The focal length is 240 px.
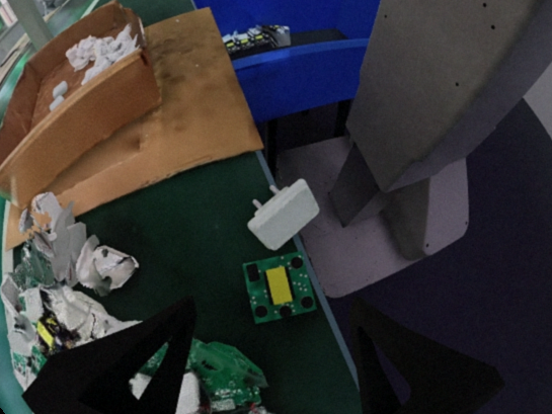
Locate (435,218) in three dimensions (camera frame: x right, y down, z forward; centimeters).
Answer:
(41.9, 3.2, 53.5)

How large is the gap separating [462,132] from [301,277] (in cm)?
25.8

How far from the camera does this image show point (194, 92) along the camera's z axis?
24.0 cm

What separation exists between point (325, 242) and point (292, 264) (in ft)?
1.766

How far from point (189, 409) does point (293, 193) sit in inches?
6.11

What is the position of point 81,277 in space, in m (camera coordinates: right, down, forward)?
(-0.161, 0.060, 0.146)

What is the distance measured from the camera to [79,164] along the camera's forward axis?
21.1 cm

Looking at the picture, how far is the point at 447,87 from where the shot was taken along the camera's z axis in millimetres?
183

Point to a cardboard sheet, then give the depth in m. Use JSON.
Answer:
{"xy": [142, 154], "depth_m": 0.212}

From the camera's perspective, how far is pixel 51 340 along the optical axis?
0.114 metres

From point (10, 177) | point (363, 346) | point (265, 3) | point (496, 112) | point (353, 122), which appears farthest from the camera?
point (265, 3)

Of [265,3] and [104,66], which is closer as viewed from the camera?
[104,66]

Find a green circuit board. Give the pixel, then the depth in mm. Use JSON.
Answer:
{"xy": [290, 281], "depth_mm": 157}

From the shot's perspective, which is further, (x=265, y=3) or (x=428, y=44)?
(x=265, y=3)

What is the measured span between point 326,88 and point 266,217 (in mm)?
478

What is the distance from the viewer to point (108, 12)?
301mm

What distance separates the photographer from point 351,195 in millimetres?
566

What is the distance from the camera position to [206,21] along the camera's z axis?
0.309 m

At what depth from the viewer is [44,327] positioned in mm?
117
